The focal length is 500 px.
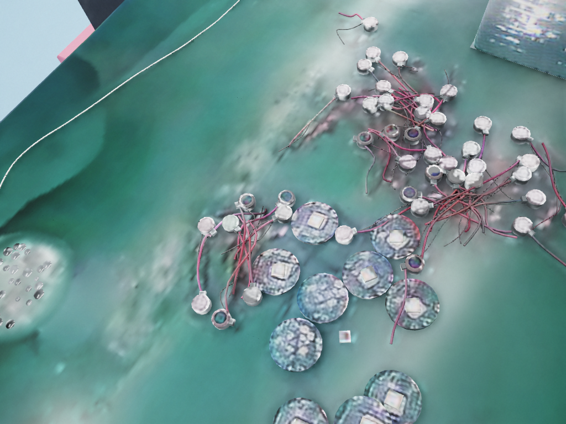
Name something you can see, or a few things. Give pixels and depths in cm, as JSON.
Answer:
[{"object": "mottled round disc", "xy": [280, 276], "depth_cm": 21.3}, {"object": "small round cylinder", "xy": [230, 220], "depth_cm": 22.7}]

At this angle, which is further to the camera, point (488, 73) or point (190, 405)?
point (488, 73)

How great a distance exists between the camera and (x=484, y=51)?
0.853 ft

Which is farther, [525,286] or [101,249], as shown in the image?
[101,249]

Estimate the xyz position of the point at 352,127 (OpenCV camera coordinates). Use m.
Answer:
(0.034, -0.042, 0.249)

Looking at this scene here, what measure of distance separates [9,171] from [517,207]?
24.9 centimetres

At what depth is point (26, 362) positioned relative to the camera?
21.3 centimetres

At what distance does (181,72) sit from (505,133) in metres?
0.173

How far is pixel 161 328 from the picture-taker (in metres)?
0.213

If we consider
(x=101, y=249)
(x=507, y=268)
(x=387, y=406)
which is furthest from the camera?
(x=101, y=249)

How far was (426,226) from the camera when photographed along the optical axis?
8.48 inches

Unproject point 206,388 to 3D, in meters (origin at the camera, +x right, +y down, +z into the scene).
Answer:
(-0.030, 0.070, 0.198)

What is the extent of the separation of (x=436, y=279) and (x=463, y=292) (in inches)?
0.45

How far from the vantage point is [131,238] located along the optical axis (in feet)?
0.772

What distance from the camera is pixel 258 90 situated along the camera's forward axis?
0.881 feet

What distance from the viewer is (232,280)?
0.219 metres

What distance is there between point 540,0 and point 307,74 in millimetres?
114

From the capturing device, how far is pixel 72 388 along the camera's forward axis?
8.08 inches
